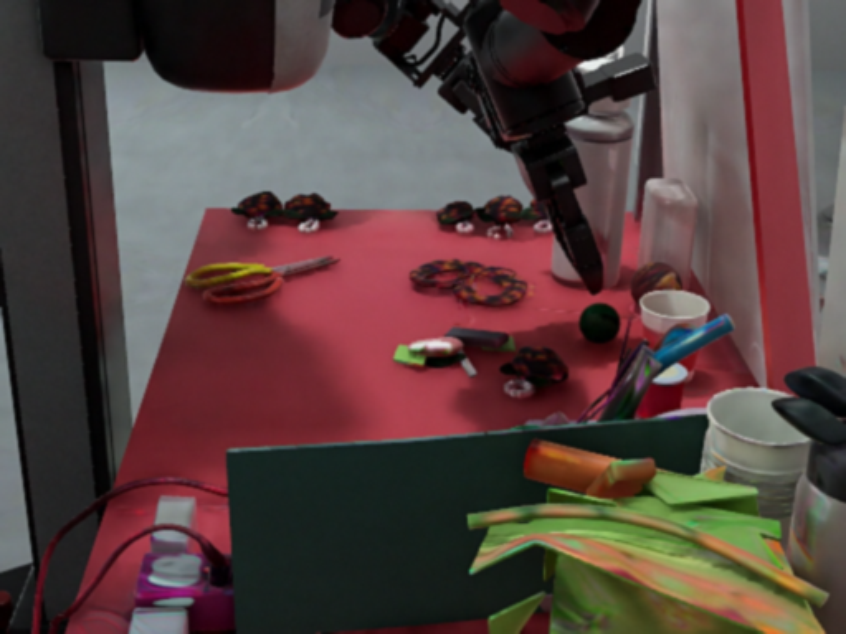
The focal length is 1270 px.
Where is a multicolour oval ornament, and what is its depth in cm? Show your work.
Position in the image: (306, 203)
Edges: (293, 196), (320, 223)
Span in the image = √((320 - 293)² + (223 - 196)²) = 38 px
Real span ≈ 5.2 cm
Distance from the camera = focal length · real span / span in the image = 1270 · 5.2 / 38 = 173.8 cm
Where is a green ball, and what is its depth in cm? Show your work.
Position in the image: (597, 322)
Edges: (585, 308), (614, 338)
Span in the image = √((614 - 585)² + (338 - 308)²) = 42 px
Real span ≈ 4.5 cm
Distance from the camera = focal length · real span / span in the image = 1270 · 4.5 / 42 = 136.1 cm
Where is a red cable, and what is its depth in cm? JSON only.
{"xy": [133, 484], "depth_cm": 107.6}
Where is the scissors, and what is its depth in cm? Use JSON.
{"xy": [250, 298], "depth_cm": 145.0}
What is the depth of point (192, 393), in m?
1.26
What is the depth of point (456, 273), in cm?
155.7
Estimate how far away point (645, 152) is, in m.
1.70
